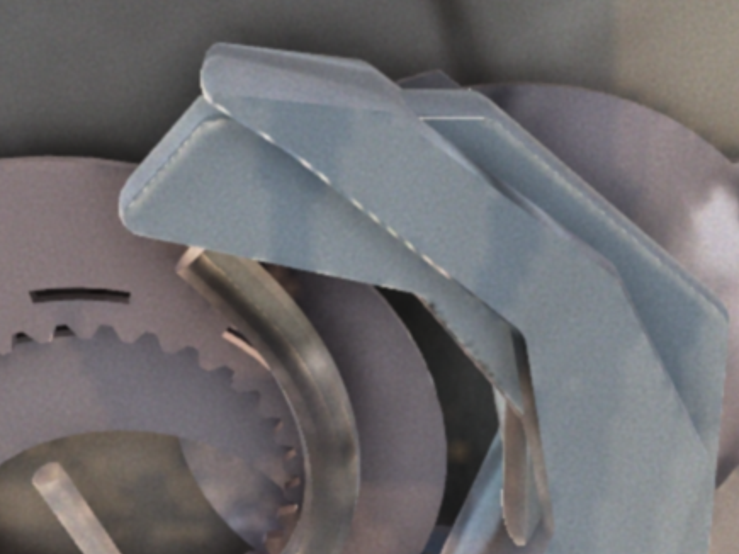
Depth reading at the angular curved grey plate near (325, 135)? [cm]
7.8cm
Along the viewing direction, how far away is the curved metal bar near (293, 357)? [cm]
10.3cm
Kindly provide the distance between the surface at (325, 373) and the curved metal bar near (293, 357). [cm]
0.6cm
Is the surface at (325, 373) or the surface at (411, 248) the nearer one?
the surface at (411, 248)
What's the distance to the surface at (563, 167) from the camera position? [cm]
8.9cm
From the camera's point of view, is the surface at (221, 277) more than 4cm away? (yes/no)
yes
Tell me how far it is between the surface at (221, 277) and the surface at (597, 63). [cm]
5.9cm
